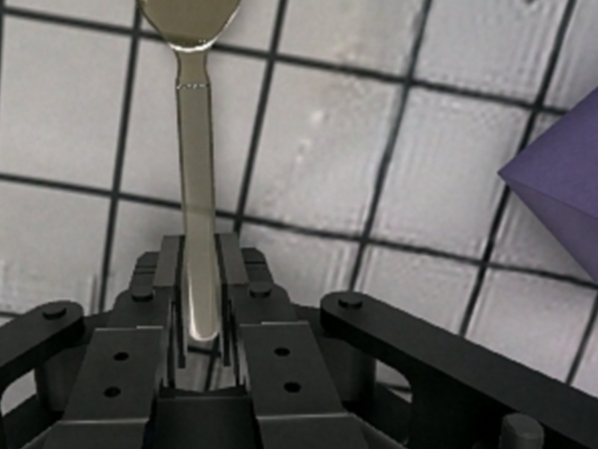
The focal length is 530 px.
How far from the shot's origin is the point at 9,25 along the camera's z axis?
0.434 ft

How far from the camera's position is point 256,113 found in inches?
6.05

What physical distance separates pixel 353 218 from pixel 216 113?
2.08 inches

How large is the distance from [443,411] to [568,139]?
95 millimetres

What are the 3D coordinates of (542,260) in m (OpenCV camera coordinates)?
(0.072, 0.010, 0.185)

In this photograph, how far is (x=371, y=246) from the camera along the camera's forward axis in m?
0.174

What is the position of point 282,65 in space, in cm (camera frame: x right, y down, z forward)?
(-0.6, -4.5, 15.0)

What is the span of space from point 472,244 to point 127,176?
108 millimetres

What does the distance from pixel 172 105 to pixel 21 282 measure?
2.96 inches

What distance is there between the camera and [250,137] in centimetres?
15.6

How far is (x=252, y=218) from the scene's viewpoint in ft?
0.539

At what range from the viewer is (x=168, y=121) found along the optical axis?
15.0 centimetres

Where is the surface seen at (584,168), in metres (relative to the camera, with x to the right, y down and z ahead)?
(0.067, -0.015, 0.148)

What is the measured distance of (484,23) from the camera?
15.7cm

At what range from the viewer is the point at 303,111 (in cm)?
15.6

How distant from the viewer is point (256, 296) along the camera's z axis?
115mm

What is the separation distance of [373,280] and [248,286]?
0.069 metres
